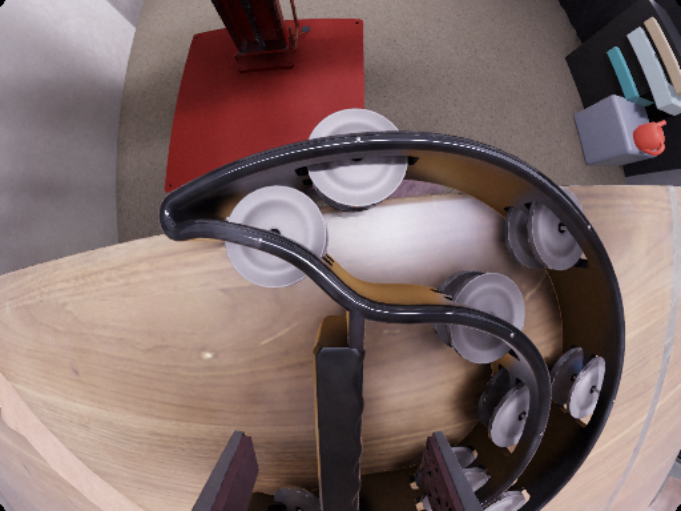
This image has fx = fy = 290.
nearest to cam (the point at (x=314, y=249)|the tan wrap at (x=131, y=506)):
the point at (x=314, y=249)
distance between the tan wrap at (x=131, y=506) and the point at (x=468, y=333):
0.307 m
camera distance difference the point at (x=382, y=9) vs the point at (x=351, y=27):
0.256 m
